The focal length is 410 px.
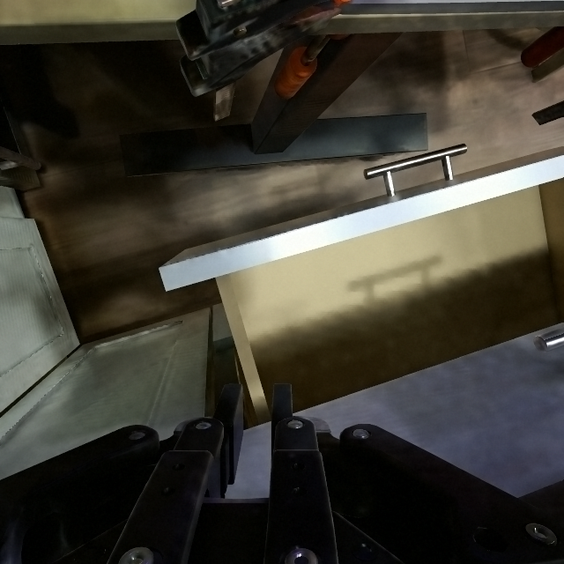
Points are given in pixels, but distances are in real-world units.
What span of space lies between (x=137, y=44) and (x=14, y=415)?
828mm

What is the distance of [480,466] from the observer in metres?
0.224

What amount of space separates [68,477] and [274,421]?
59 millimetres

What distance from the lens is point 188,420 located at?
13.6 cm

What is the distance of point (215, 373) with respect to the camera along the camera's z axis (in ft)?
1.771

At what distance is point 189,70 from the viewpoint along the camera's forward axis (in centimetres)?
23.0

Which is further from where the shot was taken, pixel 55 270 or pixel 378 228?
pixel 55 270

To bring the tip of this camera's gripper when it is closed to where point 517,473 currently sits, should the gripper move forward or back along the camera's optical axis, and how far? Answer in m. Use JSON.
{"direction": "forward", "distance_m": 0.046}

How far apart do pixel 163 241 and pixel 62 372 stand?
41.0 cm

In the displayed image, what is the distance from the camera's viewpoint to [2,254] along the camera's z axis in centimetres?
67.8

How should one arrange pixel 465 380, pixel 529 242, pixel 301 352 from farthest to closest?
1. pixel 529 242
2. pixel 301 352
3. pixel 465 380

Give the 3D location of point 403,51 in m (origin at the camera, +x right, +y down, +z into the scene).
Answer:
(0.310, -0.589, 1.044)

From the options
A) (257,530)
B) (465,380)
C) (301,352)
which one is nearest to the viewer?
(257,530)

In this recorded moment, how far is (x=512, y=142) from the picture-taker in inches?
44.28

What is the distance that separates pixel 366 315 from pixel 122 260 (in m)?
0.644

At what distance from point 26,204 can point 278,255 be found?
0.868 metres

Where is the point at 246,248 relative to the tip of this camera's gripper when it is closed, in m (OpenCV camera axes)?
(-0.018, -0.077, 0.151)

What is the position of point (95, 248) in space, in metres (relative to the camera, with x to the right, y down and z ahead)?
(-0.447, -0.081, 0.979)

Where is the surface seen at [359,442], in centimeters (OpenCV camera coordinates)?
(2.1, 4.3, 11.0)

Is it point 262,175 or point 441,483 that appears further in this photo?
point 262,175

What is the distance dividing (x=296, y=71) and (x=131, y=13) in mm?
149

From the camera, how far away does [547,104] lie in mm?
1128

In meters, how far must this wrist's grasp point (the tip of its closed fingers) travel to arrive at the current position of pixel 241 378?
0.799

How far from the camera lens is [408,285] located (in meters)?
0.625

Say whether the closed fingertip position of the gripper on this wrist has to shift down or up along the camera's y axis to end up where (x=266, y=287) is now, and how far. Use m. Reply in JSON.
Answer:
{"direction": "up", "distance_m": 0.043}

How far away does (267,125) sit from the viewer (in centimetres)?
67.8

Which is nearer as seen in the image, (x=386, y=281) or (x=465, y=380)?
(x=465, y=380)
